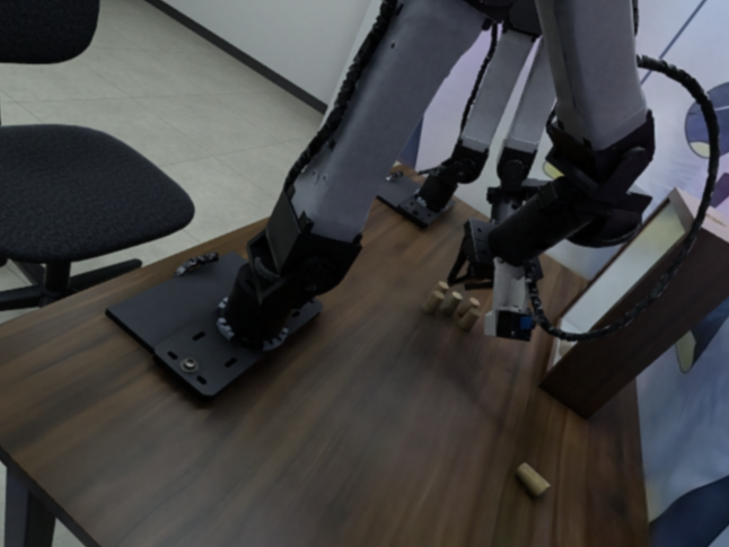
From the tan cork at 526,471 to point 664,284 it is 22.7 cm.
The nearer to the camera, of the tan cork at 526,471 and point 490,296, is the tan cork at 526,471.
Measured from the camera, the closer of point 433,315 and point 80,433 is point 80,433.
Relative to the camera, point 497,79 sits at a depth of 81.8 cm.
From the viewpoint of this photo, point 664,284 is 45.5 cm away.
